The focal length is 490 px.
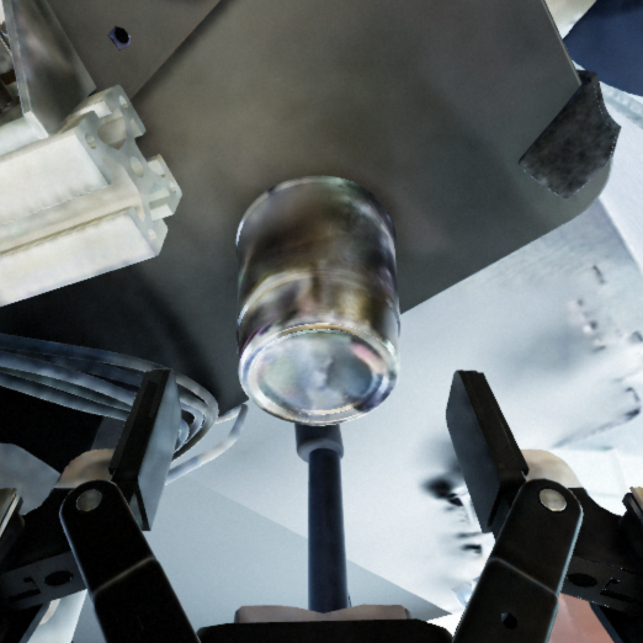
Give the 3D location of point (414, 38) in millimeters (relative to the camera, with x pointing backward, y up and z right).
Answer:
(-150, 88, 29)

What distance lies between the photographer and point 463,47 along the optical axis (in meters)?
0.15

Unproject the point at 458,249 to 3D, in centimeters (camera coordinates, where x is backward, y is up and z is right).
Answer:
(-20.3, 3.0, 5.6)

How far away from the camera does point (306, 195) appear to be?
17.1cm

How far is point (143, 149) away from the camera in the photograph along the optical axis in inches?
6.68

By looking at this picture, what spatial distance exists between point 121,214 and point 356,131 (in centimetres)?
8.6

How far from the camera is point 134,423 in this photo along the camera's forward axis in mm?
119

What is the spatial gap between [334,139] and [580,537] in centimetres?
13.5

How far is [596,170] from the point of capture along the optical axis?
17.9 cm

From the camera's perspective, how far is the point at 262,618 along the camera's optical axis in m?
0.09

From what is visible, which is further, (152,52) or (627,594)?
(152,52)

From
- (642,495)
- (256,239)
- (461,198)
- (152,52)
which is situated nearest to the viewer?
(642,495)

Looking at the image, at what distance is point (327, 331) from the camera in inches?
5.40

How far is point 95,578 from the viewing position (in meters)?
0.09

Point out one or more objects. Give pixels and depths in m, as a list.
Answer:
- metal cup (323, 345): 0.141 m

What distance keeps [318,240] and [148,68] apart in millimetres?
72

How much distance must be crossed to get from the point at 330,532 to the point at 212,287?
11.0cm

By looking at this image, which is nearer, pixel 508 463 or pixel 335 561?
pixel 508 463
